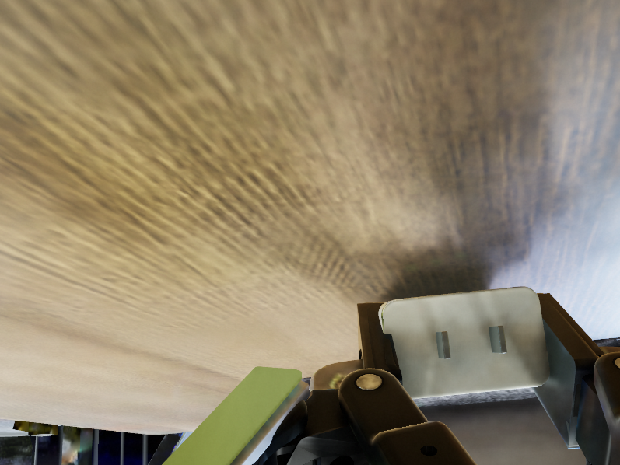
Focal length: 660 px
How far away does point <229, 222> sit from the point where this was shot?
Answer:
13.4 centimeters
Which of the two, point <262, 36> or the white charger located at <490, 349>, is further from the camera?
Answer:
The white charger located at <490, 349>
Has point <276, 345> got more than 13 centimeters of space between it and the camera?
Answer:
Yes
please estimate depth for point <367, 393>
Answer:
12.3 centimeters
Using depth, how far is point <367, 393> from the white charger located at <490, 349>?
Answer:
4.1 centimeters
